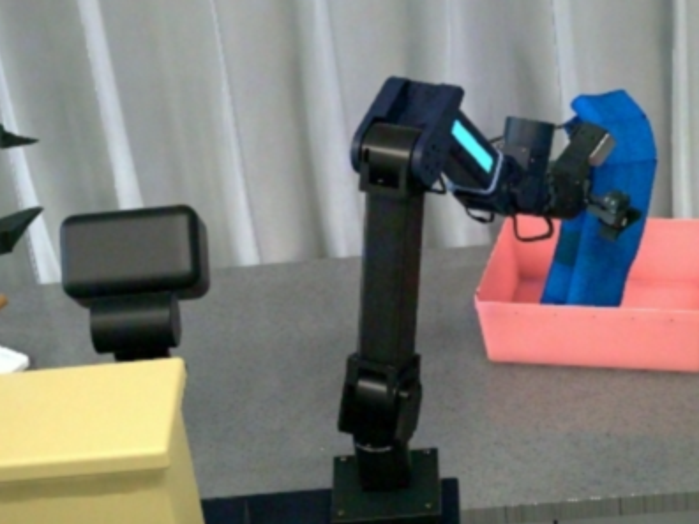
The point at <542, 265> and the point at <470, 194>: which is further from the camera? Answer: The point at <542, 265>.
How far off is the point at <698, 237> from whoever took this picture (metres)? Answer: About 2.58m.
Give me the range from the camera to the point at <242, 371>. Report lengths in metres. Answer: About 2.57m.
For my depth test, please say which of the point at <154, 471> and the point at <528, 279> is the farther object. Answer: The point at <528, 279>.
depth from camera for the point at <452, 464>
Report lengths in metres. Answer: About 2.33m.
